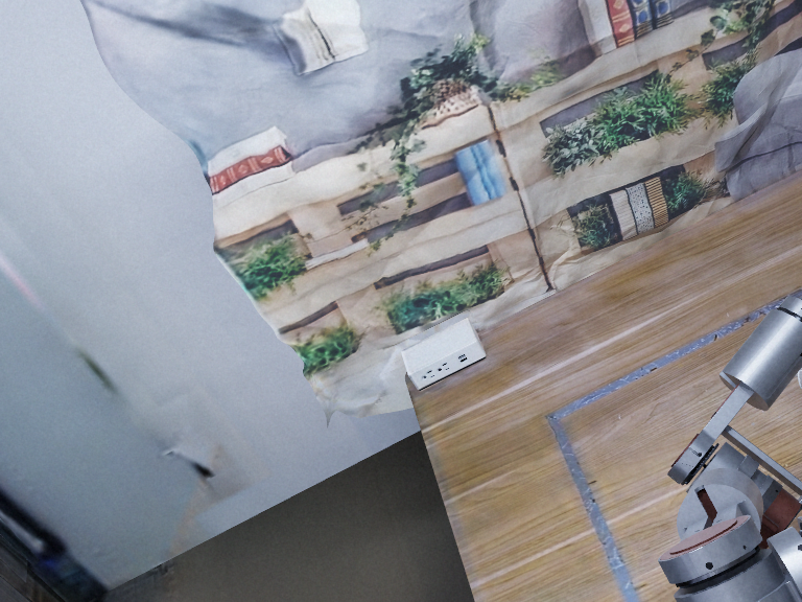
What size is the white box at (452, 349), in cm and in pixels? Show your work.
Physical size ~ 14.2 cm
Edge pixels: (407, 372), (478, 337)
Apparent size = sqrt((478 - 407)**2 + (372 - 337)**2) = 79 px
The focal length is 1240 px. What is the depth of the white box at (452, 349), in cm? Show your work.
Distance = focal length * physical size / apparent size = 1240 * 14.2 / 79 = 222.9 cm
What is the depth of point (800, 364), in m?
1.50
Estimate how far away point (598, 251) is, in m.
2.21
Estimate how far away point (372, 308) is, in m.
2.18
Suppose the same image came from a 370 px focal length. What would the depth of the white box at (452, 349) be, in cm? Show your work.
Distance = focal length * physical size / apparent size = 370 * 14.2 / 79 = 66.5 cm
